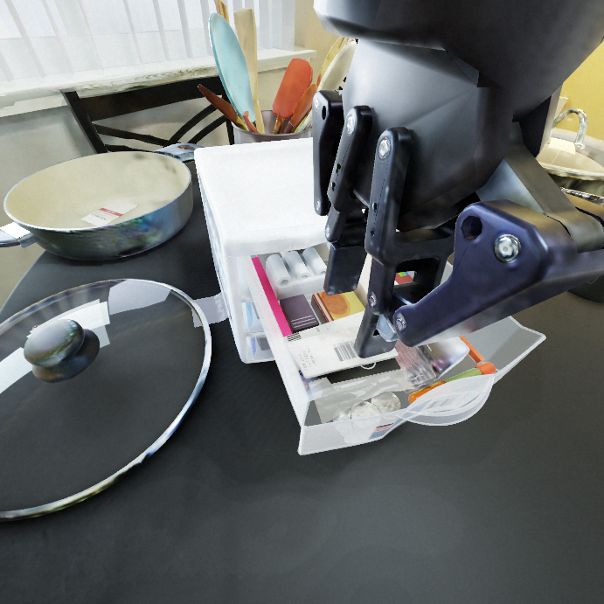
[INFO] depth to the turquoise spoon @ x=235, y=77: 36.3 centimeters
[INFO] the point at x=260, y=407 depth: 29.8 centimeters
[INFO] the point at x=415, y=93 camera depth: 8.1 centimeters
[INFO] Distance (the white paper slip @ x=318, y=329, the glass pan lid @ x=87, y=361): 24.2 centimeters
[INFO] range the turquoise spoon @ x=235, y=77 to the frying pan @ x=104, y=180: 36.9 centimeters
